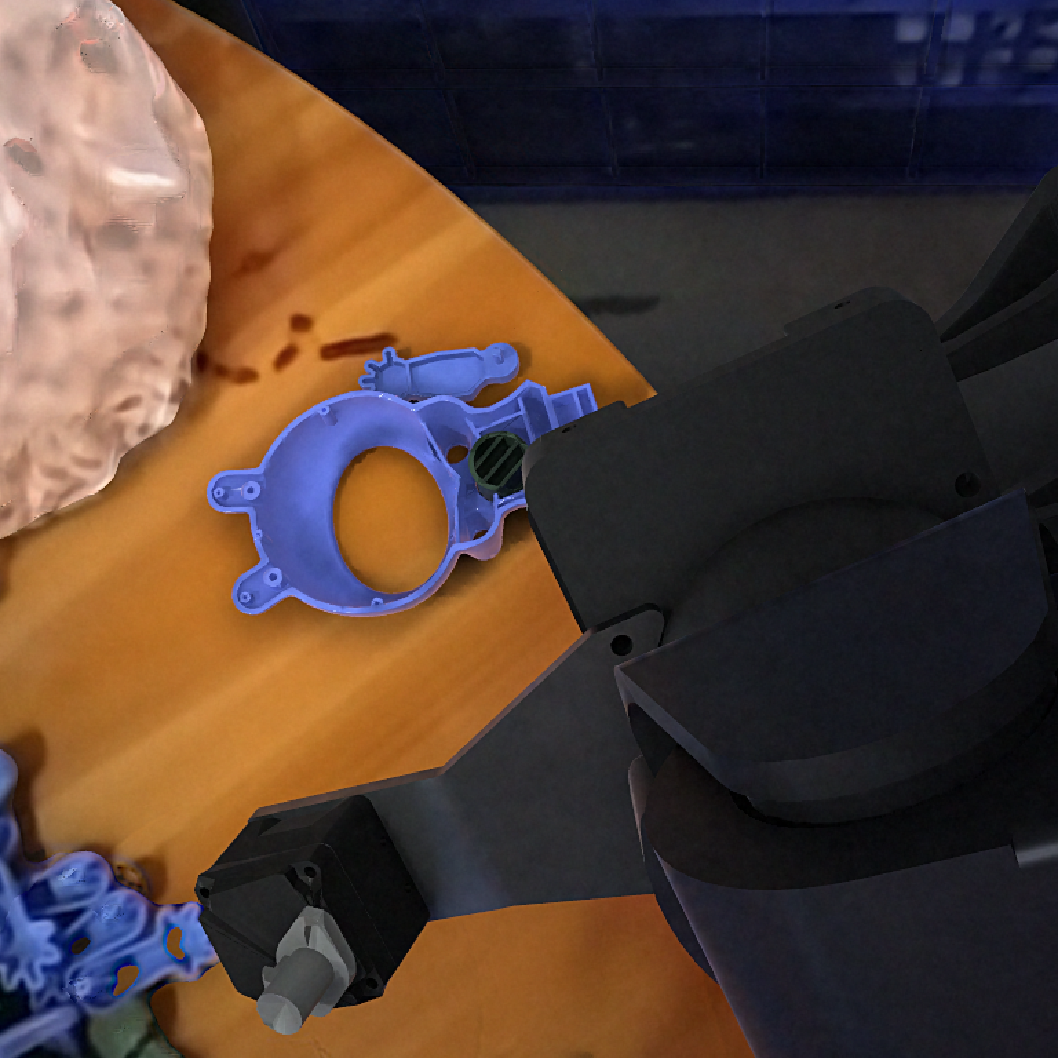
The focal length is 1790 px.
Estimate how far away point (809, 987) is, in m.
0.18
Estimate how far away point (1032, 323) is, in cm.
32.9
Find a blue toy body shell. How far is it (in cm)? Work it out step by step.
Pixel: (301, 496)
Endpoints: (398, 396), (412, 607)
Size in pixels = √((412 − 398)² + (607 − 396)²) = 211 px
Real size ≈ 5.8 cm
Distance from the camera = focal length × real size / size in pixels = 1790 × 5.8 / 211 = 49.2 cm
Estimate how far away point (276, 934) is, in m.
0.28
